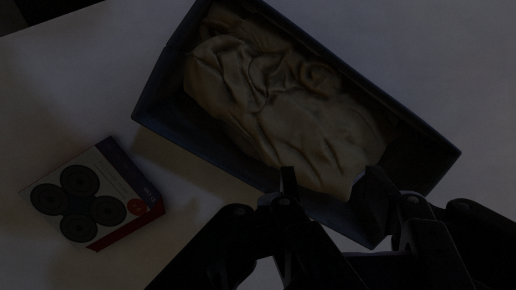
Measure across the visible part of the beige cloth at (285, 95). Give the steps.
Physical span ≈ 10.1 cm
Opposite edges: (249, 140), (318, 55)
Span in pixels = √((318 − 249)² + (140 − 55)²) = 109 px
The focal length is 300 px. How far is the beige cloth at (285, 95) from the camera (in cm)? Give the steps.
Distance from the camera = focal length × physical span / span in pixels = 300 × 10.1 / 109 = 27.8 cm
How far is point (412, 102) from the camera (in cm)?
40.9
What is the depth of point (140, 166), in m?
0.420
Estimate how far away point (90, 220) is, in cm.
39.6
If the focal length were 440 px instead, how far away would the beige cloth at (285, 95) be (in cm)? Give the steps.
Distance from the camera = focal length × physical span / span in pixels = 440 × 10.1 / 109 = 40.8 cm
